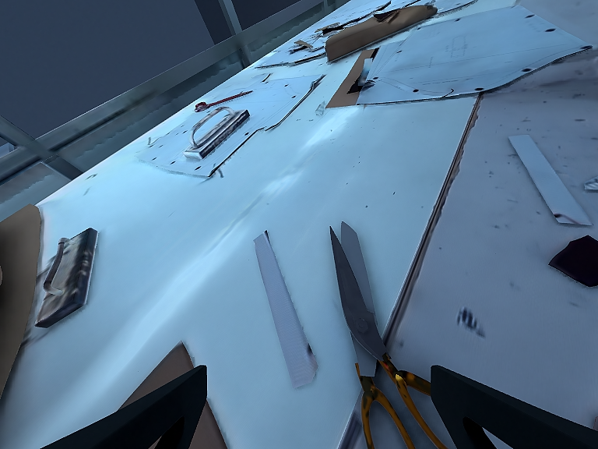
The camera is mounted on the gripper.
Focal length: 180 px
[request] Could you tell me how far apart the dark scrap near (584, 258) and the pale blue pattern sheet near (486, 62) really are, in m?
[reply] around 0.557 m
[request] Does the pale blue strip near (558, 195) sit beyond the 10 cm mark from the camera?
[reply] yes
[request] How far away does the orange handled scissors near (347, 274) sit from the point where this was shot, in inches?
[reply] around 9.2 in
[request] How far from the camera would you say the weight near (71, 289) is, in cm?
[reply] around 34.6 cm
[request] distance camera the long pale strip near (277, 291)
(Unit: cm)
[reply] around 25.9 cm
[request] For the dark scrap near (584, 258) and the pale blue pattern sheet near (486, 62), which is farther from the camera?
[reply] the pale blue pattern sheet
